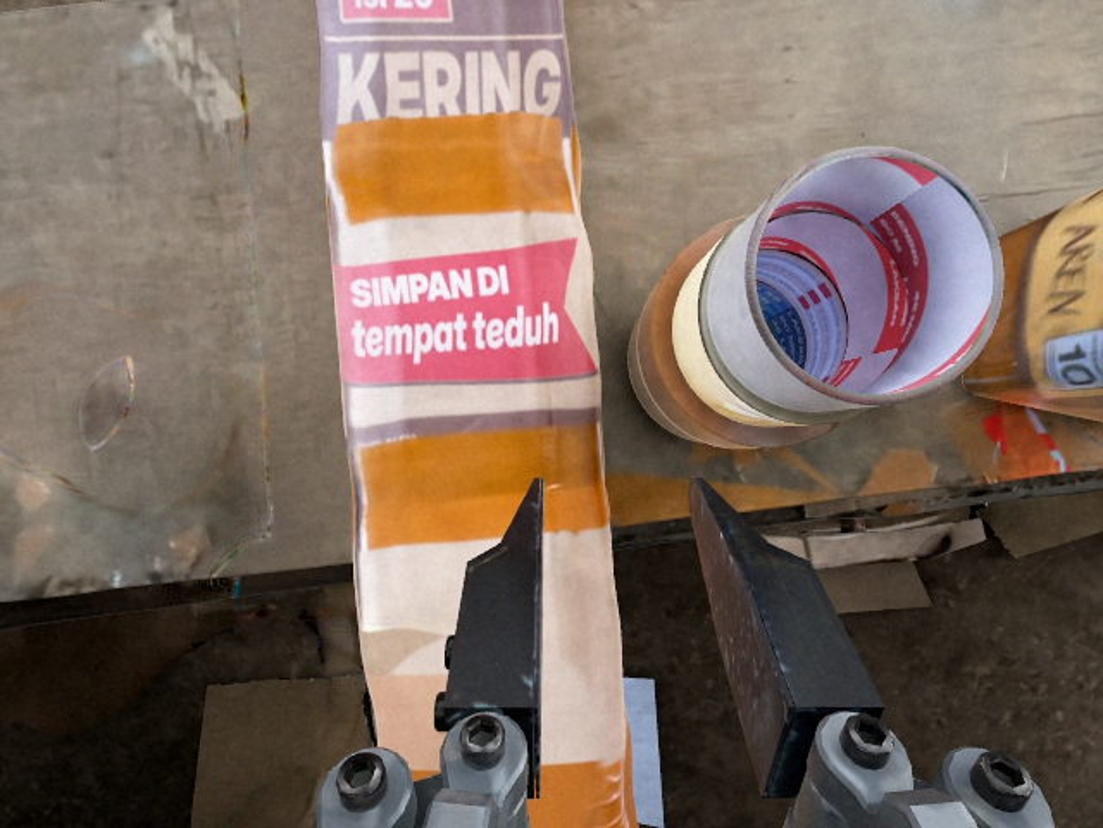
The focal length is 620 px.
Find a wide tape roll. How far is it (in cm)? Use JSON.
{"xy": [864, 359], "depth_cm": 26.5}
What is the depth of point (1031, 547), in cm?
60.5
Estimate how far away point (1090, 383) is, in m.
0.29
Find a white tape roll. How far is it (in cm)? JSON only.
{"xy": [928, 233], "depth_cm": 21.7}
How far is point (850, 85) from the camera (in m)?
0.39
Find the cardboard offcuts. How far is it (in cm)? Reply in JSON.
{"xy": [953, 537], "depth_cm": 58.9}
